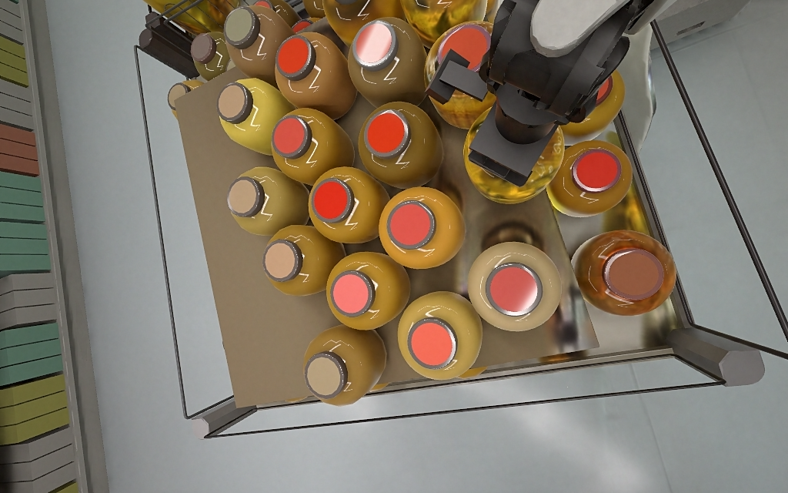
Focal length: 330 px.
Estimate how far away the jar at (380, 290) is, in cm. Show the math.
True size ≈ 13.6 cm
Opposite edges: (326, 290), (410, 290)
Size in pixels = 410 - 326 = 84 px
Depth = focal length × true size / size in pixels = 330 × 13.6 / 84 = 53.4 cm
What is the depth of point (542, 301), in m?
0.422
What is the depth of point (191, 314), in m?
1.847
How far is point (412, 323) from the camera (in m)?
0.474
